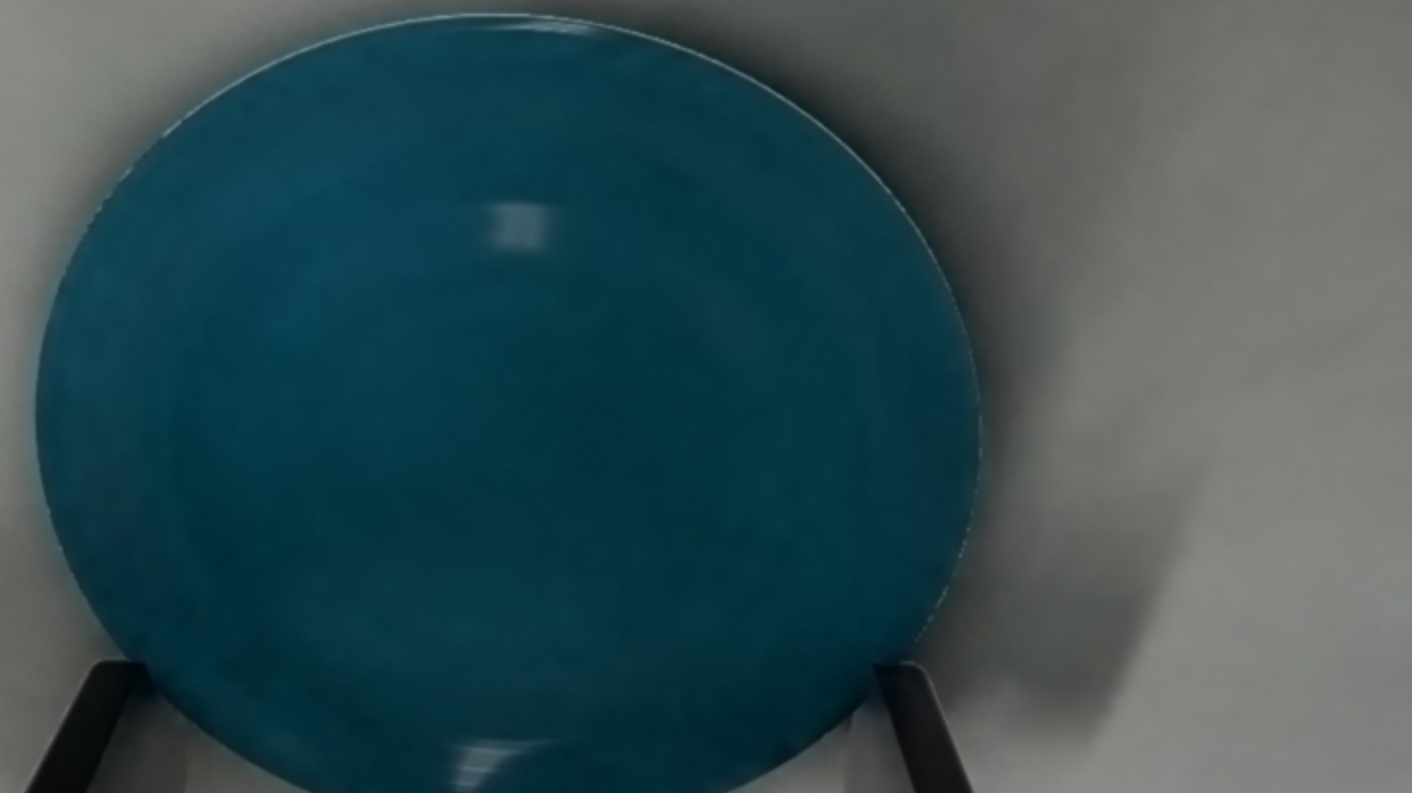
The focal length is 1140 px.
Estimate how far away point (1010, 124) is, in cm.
10.8
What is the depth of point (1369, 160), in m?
0.109
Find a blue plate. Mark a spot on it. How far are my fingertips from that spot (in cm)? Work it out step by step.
Where the fingertips would meet: at (514, 646), depth ~ 15.2 cm
Blue plate: at (619, 499), depth ~ 12.7 cm
Forward = object depth - fingertip depth = 12.7 - 15.2 = -2.5 cm
Right of the fingertips ~ 1.3 cm
Down from the fingertips ~ -1.8 cm
Straight-line distance = sqrt(forward**2 + right**2 + down**2) = sqrt((-2.5)**2 + 1.3**2 + (-1.8)**2) = 3.3 cm
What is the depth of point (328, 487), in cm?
12.6
